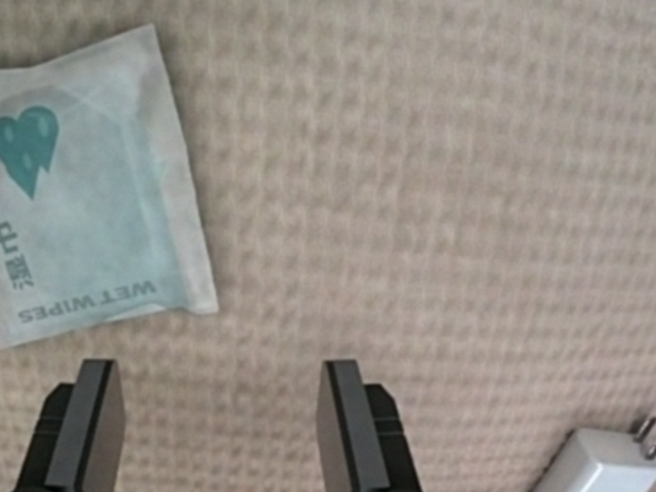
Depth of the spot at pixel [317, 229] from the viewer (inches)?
I'd say 8.5 inches.
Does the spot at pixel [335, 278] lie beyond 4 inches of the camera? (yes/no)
Yes
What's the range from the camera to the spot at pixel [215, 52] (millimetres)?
The depth is 185 millimetres.
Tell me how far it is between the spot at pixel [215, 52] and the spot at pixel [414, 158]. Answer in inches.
About 2.9 inches apart.
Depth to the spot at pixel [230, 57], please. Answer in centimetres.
18.6 centimetres or so.
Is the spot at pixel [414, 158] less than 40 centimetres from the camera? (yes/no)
Yes
